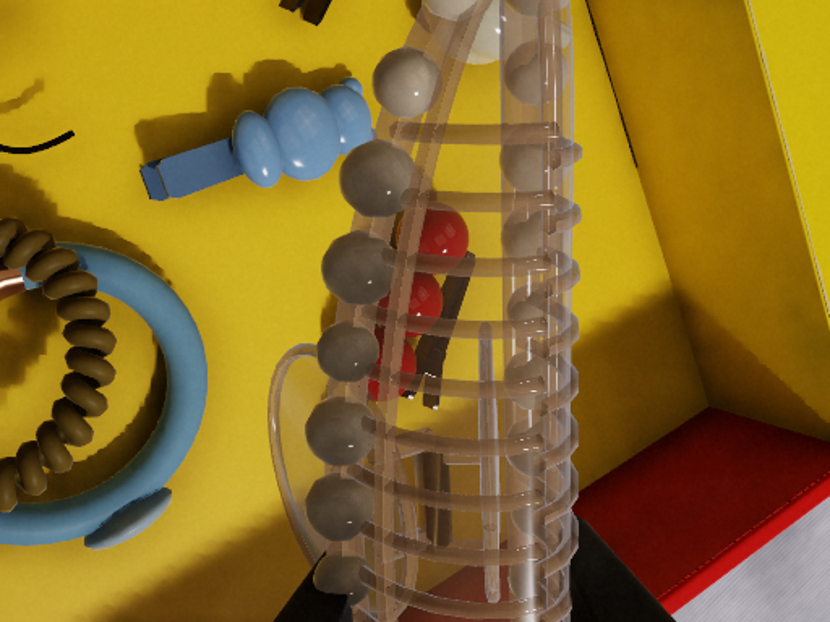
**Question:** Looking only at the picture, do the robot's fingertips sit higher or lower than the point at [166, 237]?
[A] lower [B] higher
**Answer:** [A] lower

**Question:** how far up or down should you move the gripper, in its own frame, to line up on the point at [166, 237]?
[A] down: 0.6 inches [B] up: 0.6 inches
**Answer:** [A] down: 0.6 inches

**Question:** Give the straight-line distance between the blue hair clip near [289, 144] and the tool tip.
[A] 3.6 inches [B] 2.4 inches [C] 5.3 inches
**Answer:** [C] 5.3 inches

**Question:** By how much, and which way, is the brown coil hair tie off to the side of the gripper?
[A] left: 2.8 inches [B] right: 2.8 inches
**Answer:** [A] left: 2.8 inches

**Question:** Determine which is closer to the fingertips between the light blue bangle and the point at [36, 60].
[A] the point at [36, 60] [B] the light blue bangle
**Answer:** [B] the light blue bangle

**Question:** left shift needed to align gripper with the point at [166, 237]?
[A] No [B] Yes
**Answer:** [B] Yes

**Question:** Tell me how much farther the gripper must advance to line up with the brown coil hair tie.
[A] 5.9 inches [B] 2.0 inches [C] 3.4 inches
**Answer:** [C] 3.4 inches

